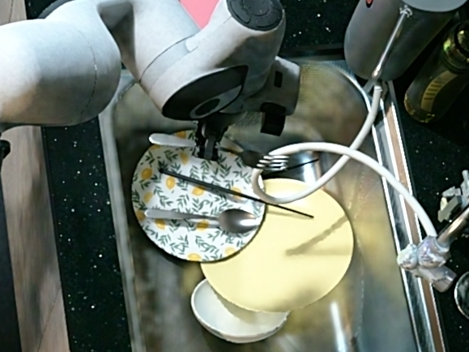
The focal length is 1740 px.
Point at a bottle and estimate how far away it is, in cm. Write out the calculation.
Location: (447, 75)
Edge pixels: (427, 60), (465, 85)
Span in pixels = sqrt((465 - 427)^2 + (85 - 60)^2) = 45 px
True span ≈ 6.1 cm
Depth = focal length * true span / span in pixels = 1740 * 6.1 / 45 = 235.9 cm
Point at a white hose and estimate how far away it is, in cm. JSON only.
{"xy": [346, 152], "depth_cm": 231.8}
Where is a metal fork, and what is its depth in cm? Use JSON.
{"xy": [251, 160], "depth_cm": 226.8}
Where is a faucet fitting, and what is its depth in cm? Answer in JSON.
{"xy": [435, 255], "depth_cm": 208.3}
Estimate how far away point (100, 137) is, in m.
2.392
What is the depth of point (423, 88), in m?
2.368
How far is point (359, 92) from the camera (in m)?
2.498
